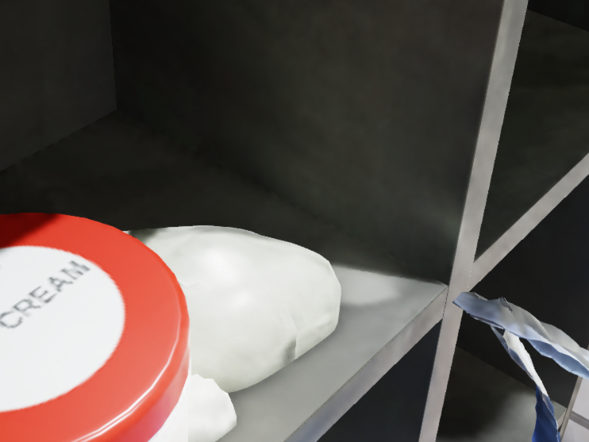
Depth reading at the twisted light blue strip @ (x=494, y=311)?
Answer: 37.6 centimeters
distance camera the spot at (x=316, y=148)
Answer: 42.9 centimeters
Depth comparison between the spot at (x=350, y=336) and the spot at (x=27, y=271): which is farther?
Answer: The spot at (x=350, y=336)
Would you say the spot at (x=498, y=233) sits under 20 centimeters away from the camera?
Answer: No
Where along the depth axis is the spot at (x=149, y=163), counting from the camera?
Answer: 47.5 centimeters
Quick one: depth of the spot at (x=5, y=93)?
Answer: 44.6 centimeters
